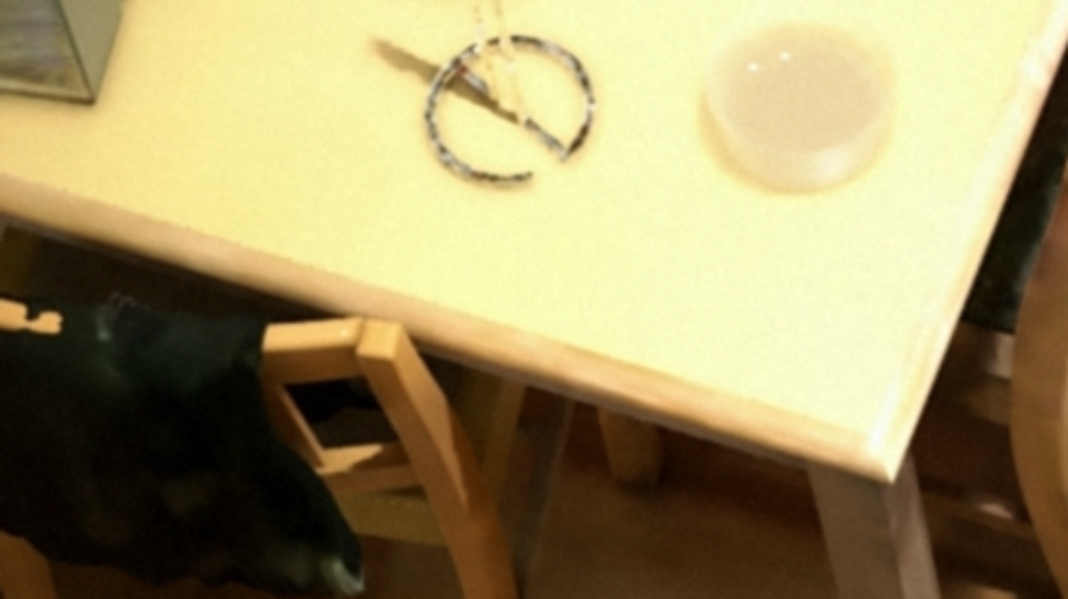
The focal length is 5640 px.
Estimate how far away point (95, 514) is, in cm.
442.4
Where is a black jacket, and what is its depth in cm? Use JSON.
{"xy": [113, 404], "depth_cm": 428.8}
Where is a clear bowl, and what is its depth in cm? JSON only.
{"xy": [840, 75], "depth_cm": 444.6}
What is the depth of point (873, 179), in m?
4.40
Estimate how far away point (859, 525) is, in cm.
441.7
